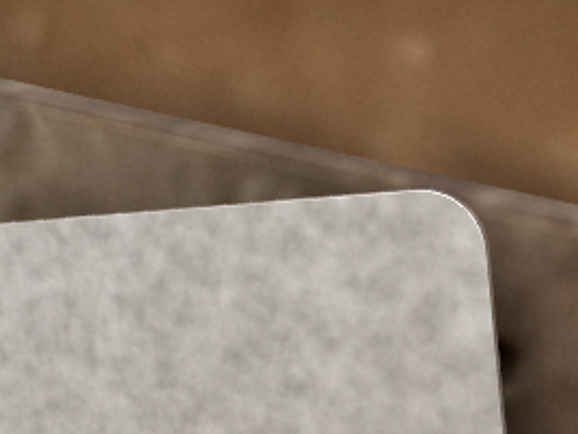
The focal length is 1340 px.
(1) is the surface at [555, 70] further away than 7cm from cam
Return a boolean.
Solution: true
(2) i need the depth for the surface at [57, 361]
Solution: 14.5cm
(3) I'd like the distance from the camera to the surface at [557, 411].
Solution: 14.0cm
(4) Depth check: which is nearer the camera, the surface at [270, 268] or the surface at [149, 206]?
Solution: the surface at [270, 268]
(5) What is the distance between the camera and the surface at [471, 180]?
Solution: 15.2cm
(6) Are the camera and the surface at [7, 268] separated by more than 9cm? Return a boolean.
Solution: true
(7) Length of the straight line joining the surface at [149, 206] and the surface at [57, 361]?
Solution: 2.3cm
